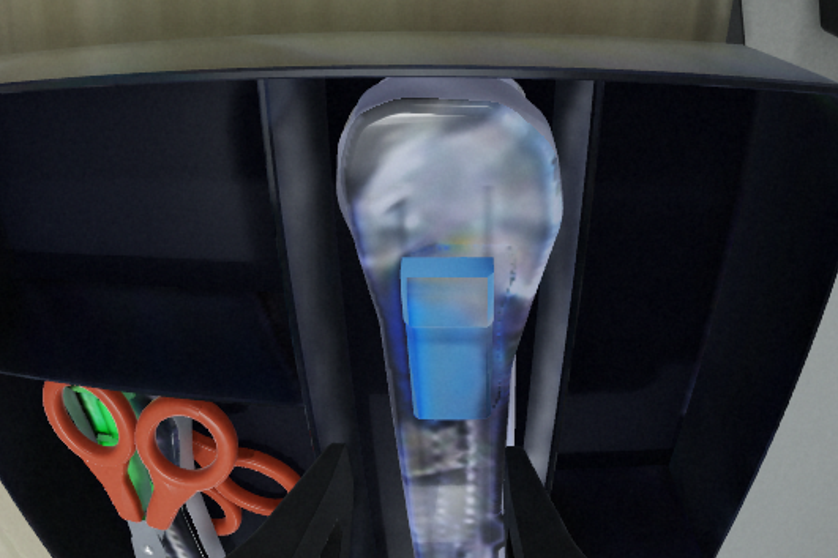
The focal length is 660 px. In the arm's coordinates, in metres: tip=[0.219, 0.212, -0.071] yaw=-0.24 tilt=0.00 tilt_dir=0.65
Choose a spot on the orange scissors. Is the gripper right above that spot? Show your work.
Orange scissors: at (183, 487)
Where the gripper would land: (428, 443)
Gap right in the image ≈ -0.060 m
Gap up in the image ≈ -0.023 m
Image right, in the arm's axes = (cos(yaw), sin(yaw)) = (cos(-0.24), sin(-0.24)) = (0.971, -0.238)
Image up, in the arm's axes = (-sin(yaw), cos(yaw)) = (0.238, 0.971)
Move = gap right × image right + gap up × image up = -0.060 × (0.971, -0.238) + (-0.023) × (0.238, 0.971) = (-0.064, -0.008) m
New position = tip + move = (0.219, 0.212) + (-0.064, -0.008) = (0.155, 0.204) m
Distance to move = √((-0.064)² + (-0.008)²) = 0.064 m
Lined up (within 0.02 m)? 0.064 ≥ 0.02, so no
